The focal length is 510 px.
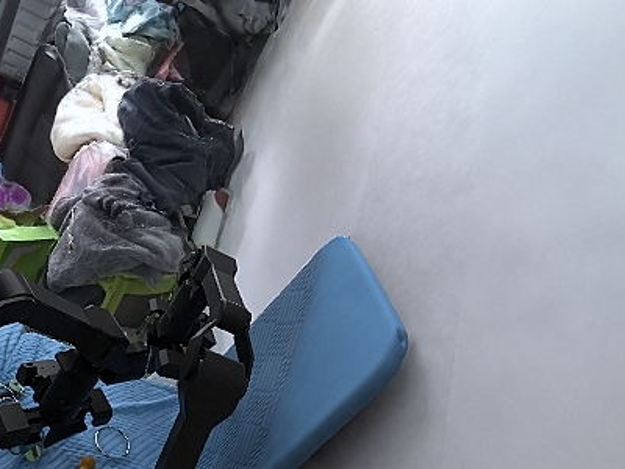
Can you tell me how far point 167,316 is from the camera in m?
0.850

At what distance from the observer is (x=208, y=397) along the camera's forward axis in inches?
23.83

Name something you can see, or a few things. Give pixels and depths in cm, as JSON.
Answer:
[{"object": "grey blanket", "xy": [125, 221], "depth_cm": 124.5}, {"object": "long white package", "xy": [216, 214], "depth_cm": 158.0}]

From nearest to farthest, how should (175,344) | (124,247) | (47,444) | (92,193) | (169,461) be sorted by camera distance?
(169,461) → (47,444) → (175,344) → (124,247) → (92,193)

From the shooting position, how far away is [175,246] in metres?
1.280

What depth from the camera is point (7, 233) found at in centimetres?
122.3

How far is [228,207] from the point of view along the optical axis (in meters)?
1.619

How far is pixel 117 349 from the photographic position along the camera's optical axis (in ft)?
2.107

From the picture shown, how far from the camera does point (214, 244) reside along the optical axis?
5.066ft

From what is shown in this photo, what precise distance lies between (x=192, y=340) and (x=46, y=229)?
3.101 feet

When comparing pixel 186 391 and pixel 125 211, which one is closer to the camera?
pixel 186 391

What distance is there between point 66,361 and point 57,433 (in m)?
0.184

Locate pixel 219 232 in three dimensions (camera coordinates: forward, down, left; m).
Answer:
(1.568, -0.007, 0.314)

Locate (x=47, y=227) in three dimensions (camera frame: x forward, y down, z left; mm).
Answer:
(1349, -21, 775)

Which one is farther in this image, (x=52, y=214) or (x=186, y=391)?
(x=52, y=214)

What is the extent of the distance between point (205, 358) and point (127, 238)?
2.380 ft

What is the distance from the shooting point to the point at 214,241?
1547 millimetres

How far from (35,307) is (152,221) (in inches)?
33.22
